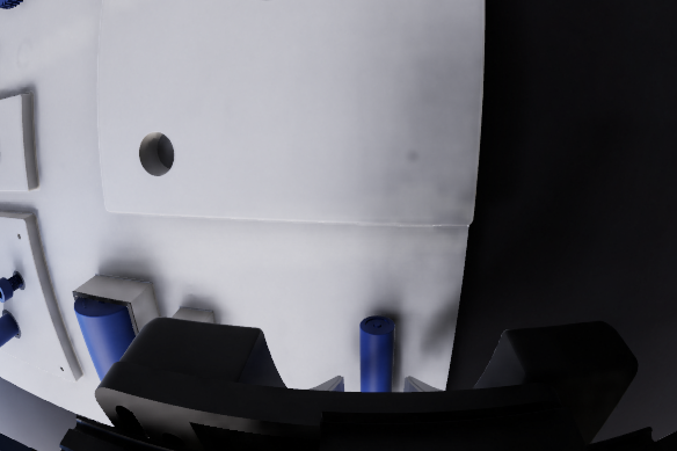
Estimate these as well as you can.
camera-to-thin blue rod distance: 14 centimeters
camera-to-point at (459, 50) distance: 11 centimeters
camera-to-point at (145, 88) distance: 12 centimeters
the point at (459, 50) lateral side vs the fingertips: right
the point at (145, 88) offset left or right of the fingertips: 9 centimeters left
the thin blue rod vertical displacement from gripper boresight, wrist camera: 3 centimeters up
